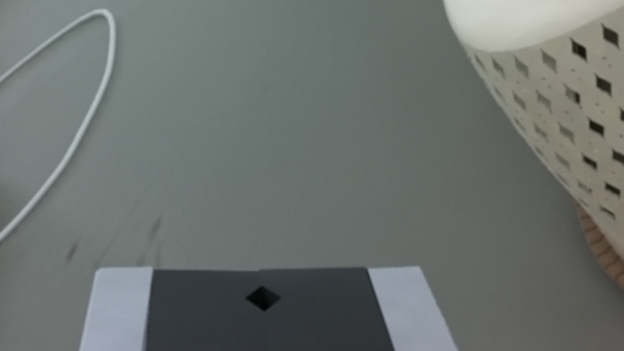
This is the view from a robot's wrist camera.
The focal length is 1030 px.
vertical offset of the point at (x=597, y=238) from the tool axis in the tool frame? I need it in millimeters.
It's 149mm down.

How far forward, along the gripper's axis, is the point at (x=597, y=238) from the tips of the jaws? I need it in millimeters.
Something like 334mm.

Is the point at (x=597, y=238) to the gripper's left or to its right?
The point at (x=597, y=238)? right.

